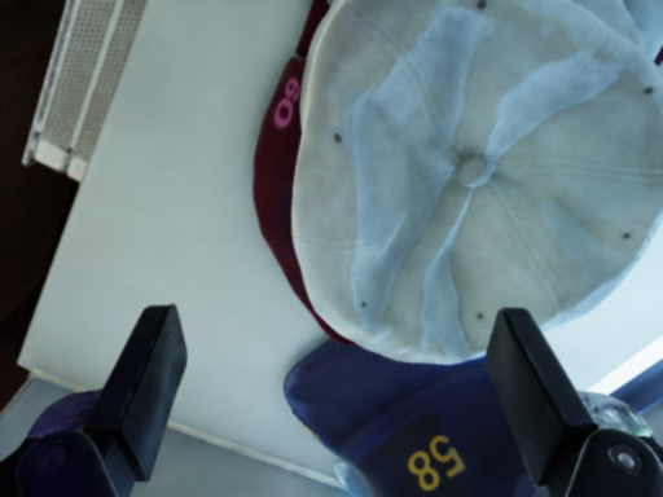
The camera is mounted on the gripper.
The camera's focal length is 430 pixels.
Q: Estimate the distance from the fingertips to the point at [390, 480]. In inches, please. No need to be exact.
A: 11
Q: Does the point at [505, 237] lie left or right of the jaws?
A: right
Q: How far is the point at [319, 61] from where the fingertips are? In inches, please. No need to be exact.
A: 4
Q: Distance from the jaw tips to the point at [505, 237] along the approach axis? In inches, please. No need to be exact.
A: 3
